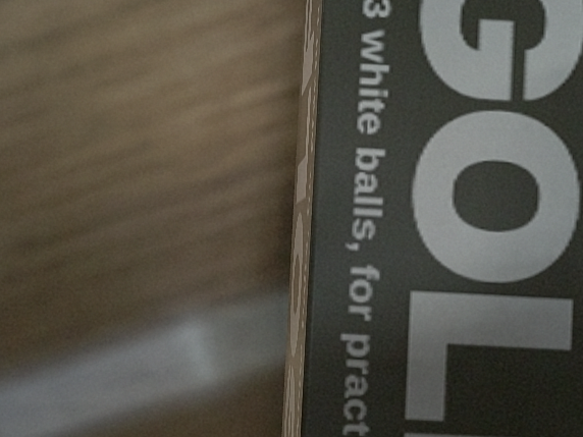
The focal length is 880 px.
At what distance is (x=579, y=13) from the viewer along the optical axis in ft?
0.369

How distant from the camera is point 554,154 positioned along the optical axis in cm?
11.2

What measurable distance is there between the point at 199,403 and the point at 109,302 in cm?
2.3

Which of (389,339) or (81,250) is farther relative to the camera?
(81,250)

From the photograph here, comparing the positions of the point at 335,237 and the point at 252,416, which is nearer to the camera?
the point at 335,237

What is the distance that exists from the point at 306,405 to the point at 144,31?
2.88 inches

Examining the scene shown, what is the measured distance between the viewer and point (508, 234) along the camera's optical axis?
11.1cm

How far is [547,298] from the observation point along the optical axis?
0.111 metres

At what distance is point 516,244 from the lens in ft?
0.364

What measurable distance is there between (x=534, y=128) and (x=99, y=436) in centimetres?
8.6

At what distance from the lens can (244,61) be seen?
14.9 cm

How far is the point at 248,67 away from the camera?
149 mm

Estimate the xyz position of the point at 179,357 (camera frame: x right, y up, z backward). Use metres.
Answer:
(-0.019, -0.023, -0.147)

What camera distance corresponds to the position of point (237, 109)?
0.489 ft

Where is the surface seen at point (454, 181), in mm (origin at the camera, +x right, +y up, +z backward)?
(20, 5, -111)

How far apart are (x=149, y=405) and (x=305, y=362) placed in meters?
0.047

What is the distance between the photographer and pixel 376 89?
11.1cm

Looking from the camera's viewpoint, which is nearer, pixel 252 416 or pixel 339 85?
pixel 339 85

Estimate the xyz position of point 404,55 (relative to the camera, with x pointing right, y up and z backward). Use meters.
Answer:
(0.014, 0.021, -0.111)

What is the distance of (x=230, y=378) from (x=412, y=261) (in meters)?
0.050
